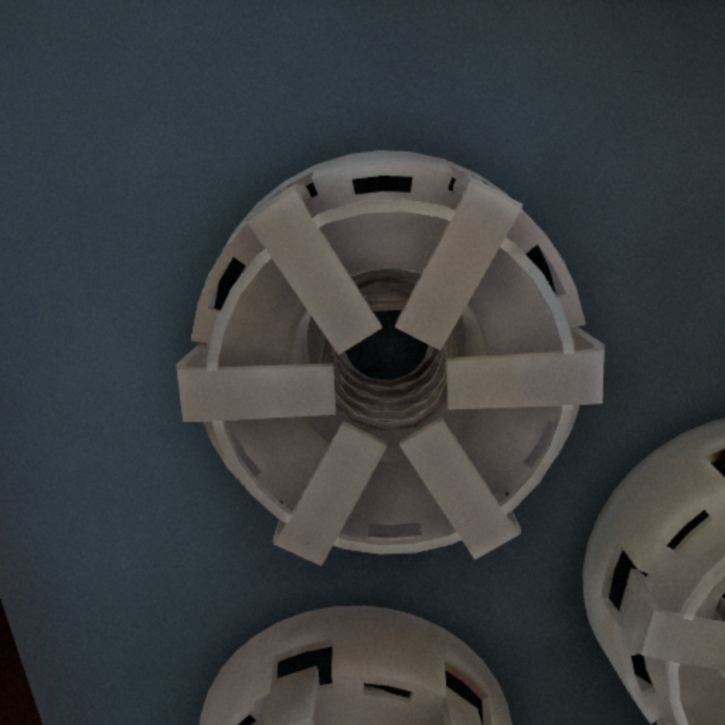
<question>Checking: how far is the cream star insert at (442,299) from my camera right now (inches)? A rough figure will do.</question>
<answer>5 in from the camera.</answer>
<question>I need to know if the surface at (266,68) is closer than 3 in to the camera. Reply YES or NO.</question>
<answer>NO</answer>
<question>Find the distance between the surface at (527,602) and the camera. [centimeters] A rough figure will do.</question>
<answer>16 cm from the camera.</answer>
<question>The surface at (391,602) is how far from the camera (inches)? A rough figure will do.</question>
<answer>I'd estimate 6 in.</answer>
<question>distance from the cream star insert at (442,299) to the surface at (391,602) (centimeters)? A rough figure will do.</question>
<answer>About 7 cm.</answer>
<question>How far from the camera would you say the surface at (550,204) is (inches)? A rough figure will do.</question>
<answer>The depth is 6 in.</answer>
